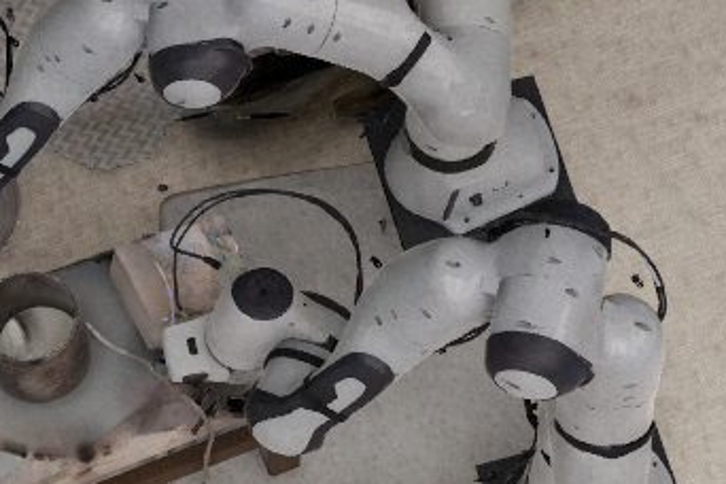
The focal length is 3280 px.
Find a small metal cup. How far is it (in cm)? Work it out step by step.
Pixel: (43, 366)
Opposite edges: (6, 278), (61, 398)
Span in pixels = √((61 − 6)² + (398 − 278)²) = 132 px
Actual span ≈ 16.0 cm
Distance = focal length × actual span / span in pixels = 3280 × 16.0 / 132 = 397.6 cm
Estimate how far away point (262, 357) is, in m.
3.778
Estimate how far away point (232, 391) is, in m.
3.875
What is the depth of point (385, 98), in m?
4.451
